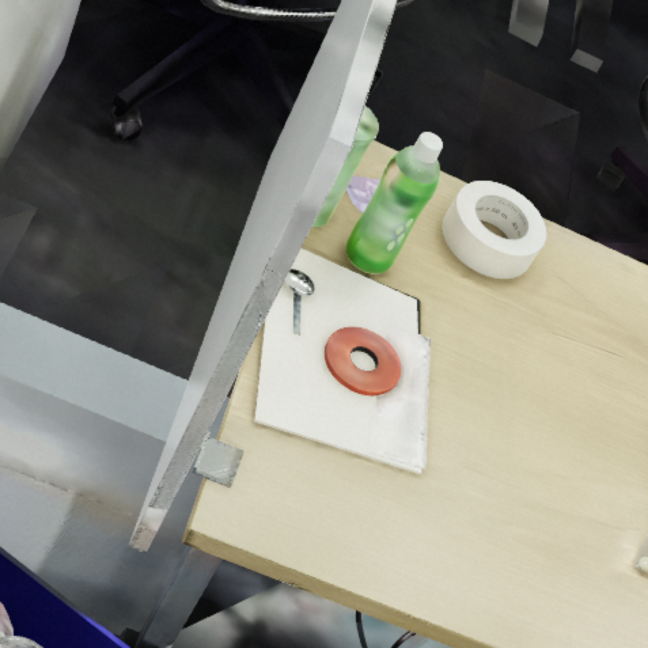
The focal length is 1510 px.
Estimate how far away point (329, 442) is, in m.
1.733
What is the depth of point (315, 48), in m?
3.245
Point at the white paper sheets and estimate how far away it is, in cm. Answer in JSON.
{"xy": [298, 408], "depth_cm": 174.3}
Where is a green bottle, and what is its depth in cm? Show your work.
Location: (405, 174)
Edges: (375, 190), (420, 214)
Size in the image = sqrt((420 - 375)^2 + (214 - 190)^2) = 51 px
Actual size: about 6.4 cm
Depth = focal length * actual size / size in the image = 1510 * 6.4 / 51 = 189.5 cm
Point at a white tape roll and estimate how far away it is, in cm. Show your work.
Location: (500, 264)
Edges: (452, 202), (535, 257)
Size in the image = sqrt((535 - 452)^2 + (257 - 202)^2) = 100 px
Actual size: about 13.2 cm
Depth = focal length * actual size / size in the image = 1510 * 13.2 / 100 = 199.3 cm
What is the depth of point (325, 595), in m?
1.641
